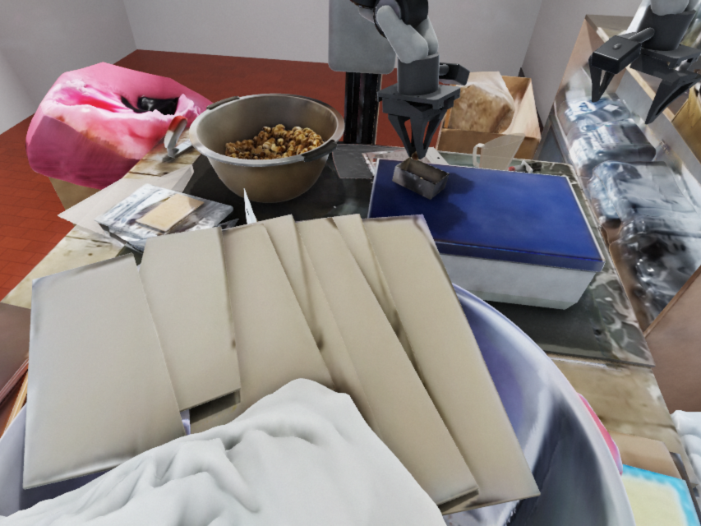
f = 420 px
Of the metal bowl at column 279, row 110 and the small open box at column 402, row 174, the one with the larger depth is the metal bowl.
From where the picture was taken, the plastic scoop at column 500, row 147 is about 872 mm away.
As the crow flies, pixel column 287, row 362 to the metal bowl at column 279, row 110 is 758 mm.
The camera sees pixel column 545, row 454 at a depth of 337 mm.
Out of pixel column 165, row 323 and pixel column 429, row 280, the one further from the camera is pixel column 429, row 280.
